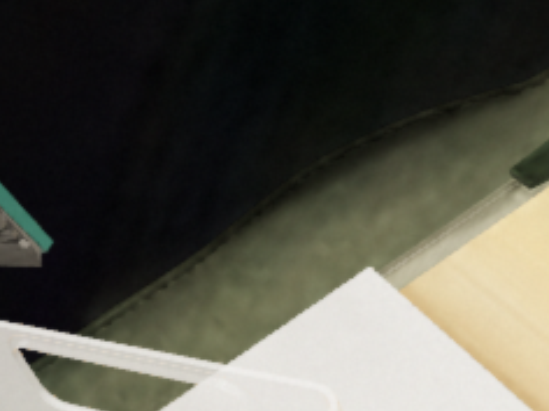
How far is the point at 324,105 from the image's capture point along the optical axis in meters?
1.638

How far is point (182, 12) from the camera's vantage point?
1.505m

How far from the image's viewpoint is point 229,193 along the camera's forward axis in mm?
1621

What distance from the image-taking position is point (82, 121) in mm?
1485

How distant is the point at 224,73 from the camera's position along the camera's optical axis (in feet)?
5.128

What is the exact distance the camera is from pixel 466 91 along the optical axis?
1659 mm

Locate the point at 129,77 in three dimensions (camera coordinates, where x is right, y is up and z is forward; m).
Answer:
(-0.138, 0.122, 1.495)

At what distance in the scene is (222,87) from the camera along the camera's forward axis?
156.8 cm

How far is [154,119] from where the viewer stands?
1.531 meters

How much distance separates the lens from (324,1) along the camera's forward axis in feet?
5.146
